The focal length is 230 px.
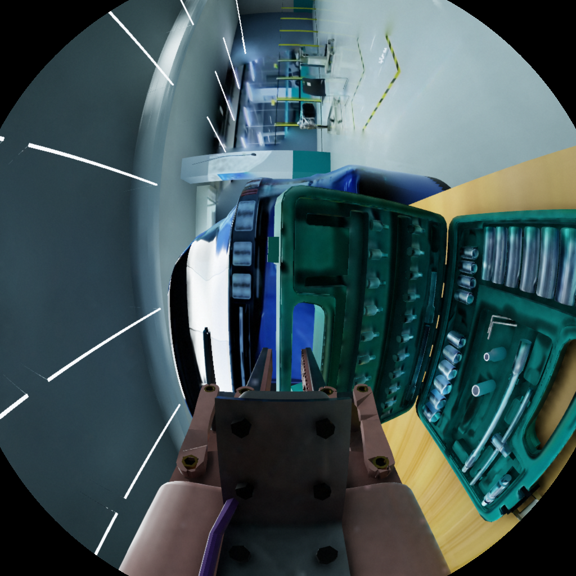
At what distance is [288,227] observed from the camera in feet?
0.487

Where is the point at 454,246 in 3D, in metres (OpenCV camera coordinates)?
(0.178, -0.044, 0.193)

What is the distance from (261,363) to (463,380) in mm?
202

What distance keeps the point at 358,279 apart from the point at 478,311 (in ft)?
0.411

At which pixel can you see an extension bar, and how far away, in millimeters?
(475, 453), 116 millimeters

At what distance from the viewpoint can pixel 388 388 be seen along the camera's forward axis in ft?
0.731

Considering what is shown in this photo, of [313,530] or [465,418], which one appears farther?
[465,418]

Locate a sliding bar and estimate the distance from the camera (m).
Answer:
[496, 436], 0.100 m

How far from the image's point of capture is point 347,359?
0.201 meters

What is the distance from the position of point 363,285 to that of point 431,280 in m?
0.093

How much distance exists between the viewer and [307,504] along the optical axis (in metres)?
0.033

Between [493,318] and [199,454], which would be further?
[493,318]

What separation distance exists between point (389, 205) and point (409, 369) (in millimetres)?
184

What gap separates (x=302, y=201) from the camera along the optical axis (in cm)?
15.1

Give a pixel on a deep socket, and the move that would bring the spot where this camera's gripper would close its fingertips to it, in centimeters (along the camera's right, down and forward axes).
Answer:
(512, 262), offset (17.4, -7.5, -5.4)

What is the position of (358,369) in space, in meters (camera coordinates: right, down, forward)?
(0.067, 0.078, 0.199)

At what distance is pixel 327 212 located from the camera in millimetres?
159

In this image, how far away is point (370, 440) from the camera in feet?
0.223

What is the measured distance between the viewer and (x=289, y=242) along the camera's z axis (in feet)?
0.494

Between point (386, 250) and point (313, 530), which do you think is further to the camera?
point (386, 250)
